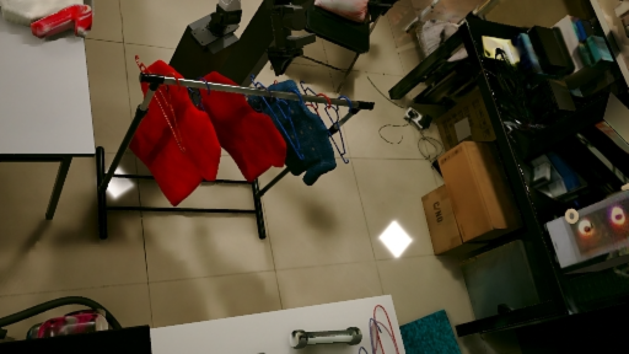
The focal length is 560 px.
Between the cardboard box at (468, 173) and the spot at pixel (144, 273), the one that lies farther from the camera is the cardboard box at (468, 173).
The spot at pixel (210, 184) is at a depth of 2.67 meters.
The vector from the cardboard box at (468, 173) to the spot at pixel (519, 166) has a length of 0.34 meters.
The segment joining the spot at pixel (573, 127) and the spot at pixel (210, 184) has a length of 1.67 meters.
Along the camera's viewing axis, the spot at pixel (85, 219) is 2.33 meters out.
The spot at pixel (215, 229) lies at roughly 2.59 meters from the camera.
